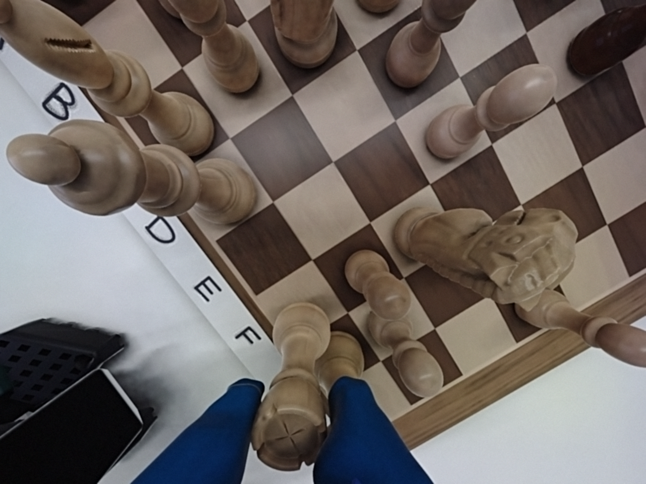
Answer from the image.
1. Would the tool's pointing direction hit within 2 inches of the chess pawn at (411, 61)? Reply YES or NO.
NO.
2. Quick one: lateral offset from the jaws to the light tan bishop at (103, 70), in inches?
2.4 inches to the left.
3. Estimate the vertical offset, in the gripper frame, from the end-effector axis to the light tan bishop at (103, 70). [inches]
3.7 inches up.
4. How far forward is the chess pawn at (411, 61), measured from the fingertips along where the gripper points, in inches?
2.0 inches.
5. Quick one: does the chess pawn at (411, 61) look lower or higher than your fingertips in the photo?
Higher.
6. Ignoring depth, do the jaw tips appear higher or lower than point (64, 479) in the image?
Higher.
